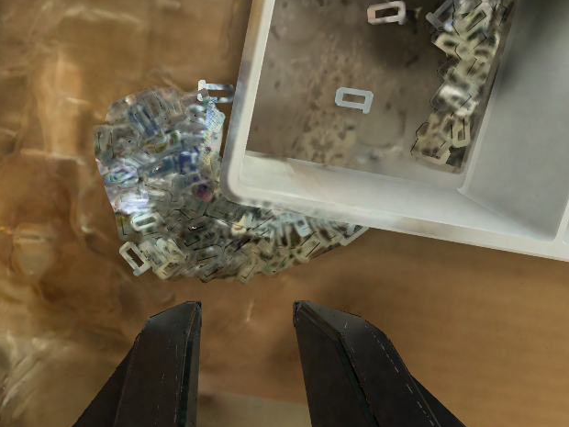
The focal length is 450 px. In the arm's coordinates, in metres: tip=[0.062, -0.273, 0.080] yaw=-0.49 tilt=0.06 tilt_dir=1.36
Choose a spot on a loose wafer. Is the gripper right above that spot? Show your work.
Loose wafer: at (339, 95)
Where the gripper would land: (238, 230)
Error right in the picture ≈ 0.030 m
Error up in the picture ≈ 0.044 m
Picture right, in the arm's axes = (cos(yaw), sin(yaw)) = (cos(-0.49), sin(-0.49)) = (0.882, -0.471)
Picture up, in the arm's axes = (-sin(yaw), cos(yaw)) = (0.471, 0.882)
Move = error right · picture right + error up · picture up = 0.030 · (0.882, -0.471) + 0.044 · (0.471, 0.882) = (0.047, 0.025) m
Target = tip + move = (0.062, -0.273) + (0.047, 0.025) = (0.109, -0.248) m
Length of the move = √(0.047² + 0.025²) = 0.053 m
Lined up (within 0.02 m)? 0.053 ≥ 0.02, so no
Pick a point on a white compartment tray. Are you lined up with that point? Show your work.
White compartment tray: at (326, 158)
Where the gripper would land: (238, 230)
Error right in the picture ≈ 0.028 m
Error up in the picture ≈ 0.024 m
Picture right, in the arm's axes = (cos(yaw), sin(yaw)) = (cos(-0.49), sin(-0.49)) = (0.882, -0.471)
Picture up, in the arm's axes = (-sin(yaw), cos(yaw)) = (0.471, 0.882)
Move = error right · picture right + error up · picture up = 0.028 · (0.882, -0.471) + 0.024 · (0.471, 0.882) = (0.036, 0.008) m
Target = tip + move = (0.062, -0.273) + (0.036, 0.008) = (0.098, -0.265) m
Length of the move = √(0.036² + 0.008²) = 0.037 m
Lined up (within 0.02 m)? 0.037 ≥ 0.02, so no
